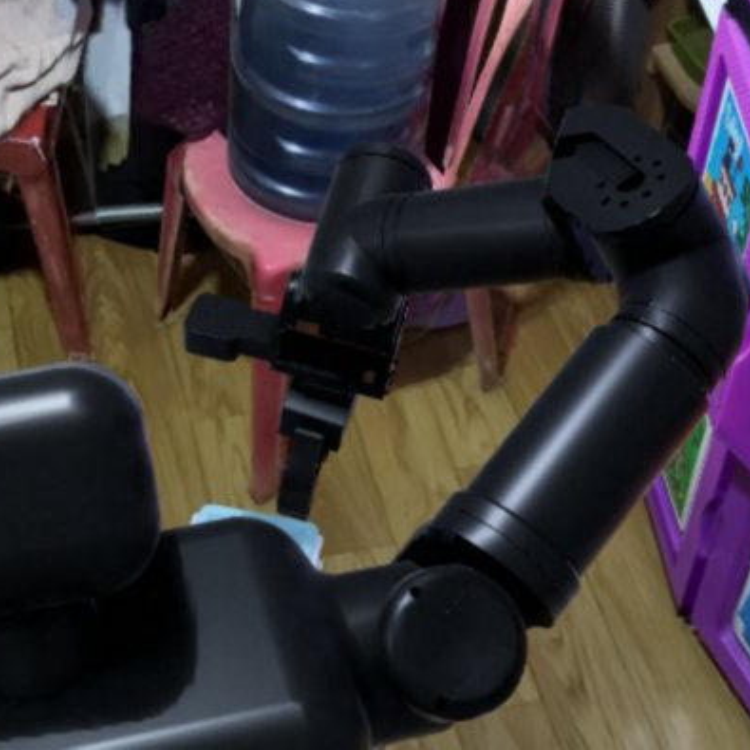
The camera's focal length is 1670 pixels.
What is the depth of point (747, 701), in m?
2.182
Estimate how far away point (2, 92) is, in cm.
244.1
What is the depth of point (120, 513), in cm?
83.0
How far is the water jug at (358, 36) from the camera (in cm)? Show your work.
True size ≈ 26.3 cm
Edge pixels: (230, 33), (430, 39)
Apparent size = sqrt((430 - 230)^2 + (39 - 33)^2) = 200 px
Distance from the camera = focal length * true size / apparent size = 1670 * 26.3 / 200 = 219.6 cm
